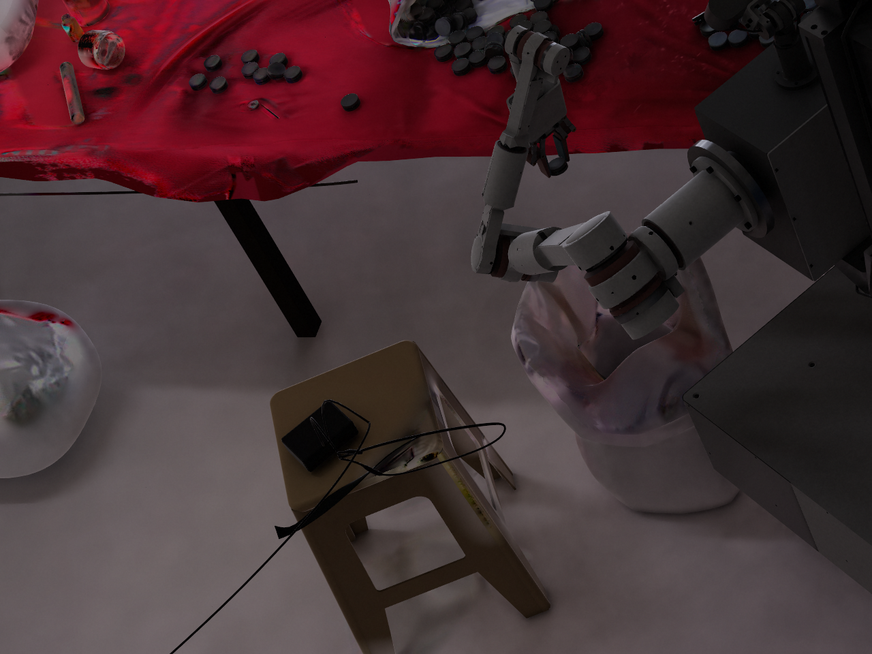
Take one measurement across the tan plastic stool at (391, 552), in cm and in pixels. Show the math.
Real span: about 33.3 cm
Endpoints: (322, 572), (505, 522)
Apparent span = sqrt((505 - 322)^2 + (572 - 522)^2) = 190 px
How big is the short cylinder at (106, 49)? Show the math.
Real span: about 8.9 cm
Endpoints: (77, 47), (124, 51)
Apparent span = sqrt((124 - 77)^2 + (51 - 47)^2) = 47 px
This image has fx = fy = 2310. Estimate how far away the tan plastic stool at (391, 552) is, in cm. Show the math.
Depth = focal length * real span / apparent span = 2310 * 33.3 / 190 = 404.9 cm
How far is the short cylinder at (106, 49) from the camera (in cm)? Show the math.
Depth = focal length * real span / apparent span = 2310 * 8.9 / 47 = 437.4 cm
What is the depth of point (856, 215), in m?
3.373
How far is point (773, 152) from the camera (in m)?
3.207
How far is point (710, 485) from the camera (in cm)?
409.8
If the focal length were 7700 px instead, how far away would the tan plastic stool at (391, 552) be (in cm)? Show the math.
Depth = focal length * real span / apparent span = 7700 * 33.3 / 190 = 1349.5 cm
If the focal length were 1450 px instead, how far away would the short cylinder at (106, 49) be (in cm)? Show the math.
Depth = focal length * real span / apparent span = 1450 * 8.9 / 47 = 274.6 cm
